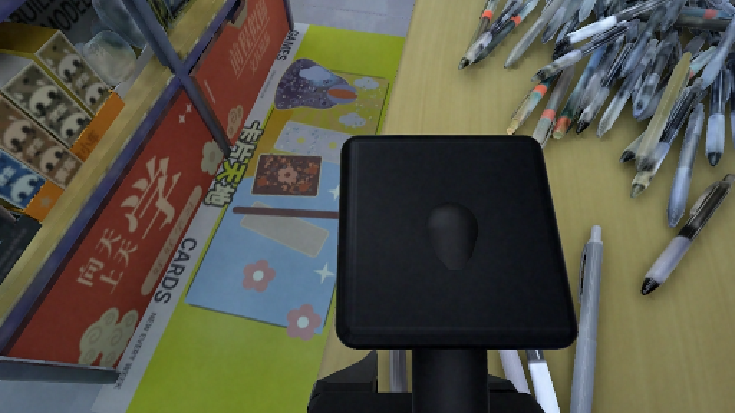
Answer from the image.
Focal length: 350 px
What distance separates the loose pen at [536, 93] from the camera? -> 31.7 centimeters
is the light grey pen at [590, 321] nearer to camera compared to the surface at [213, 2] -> Yep
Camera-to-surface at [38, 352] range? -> 68.8 centimeters
